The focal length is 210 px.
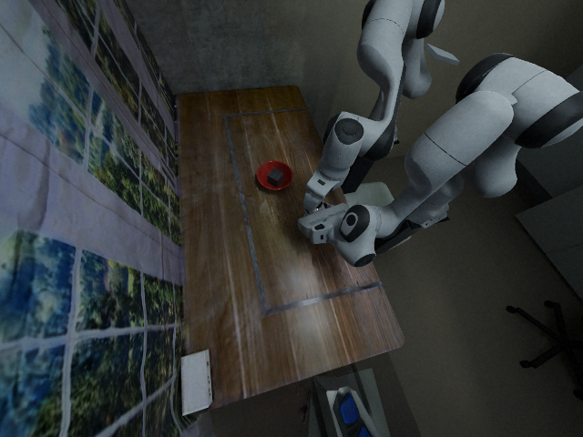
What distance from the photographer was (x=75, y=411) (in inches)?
10.48

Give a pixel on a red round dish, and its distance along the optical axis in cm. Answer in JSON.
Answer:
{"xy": [261, 171], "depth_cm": 97.9}

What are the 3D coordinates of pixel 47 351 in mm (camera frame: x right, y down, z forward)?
(-289, 158, 250)

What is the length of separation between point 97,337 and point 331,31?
1.543 meters

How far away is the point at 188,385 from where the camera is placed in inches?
23.75

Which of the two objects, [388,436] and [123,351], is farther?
[388,436]

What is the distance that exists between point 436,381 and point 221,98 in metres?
2.287

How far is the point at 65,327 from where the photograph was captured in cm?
27.7

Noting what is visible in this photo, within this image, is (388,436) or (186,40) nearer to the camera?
(186,40)

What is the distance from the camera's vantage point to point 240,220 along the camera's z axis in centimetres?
89.8

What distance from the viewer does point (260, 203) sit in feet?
3.097

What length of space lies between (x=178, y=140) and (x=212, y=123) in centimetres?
20.4

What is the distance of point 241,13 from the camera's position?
3.256 ft

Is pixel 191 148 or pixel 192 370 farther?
pixel 191 148

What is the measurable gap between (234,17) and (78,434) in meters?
1.426

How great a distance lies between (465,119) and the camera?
0.383 m

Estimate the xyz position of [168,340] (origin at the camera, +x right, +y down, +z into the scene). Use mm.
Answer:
(-337, 334, 576)

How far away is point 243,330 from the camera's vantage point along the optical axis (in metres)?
0.718
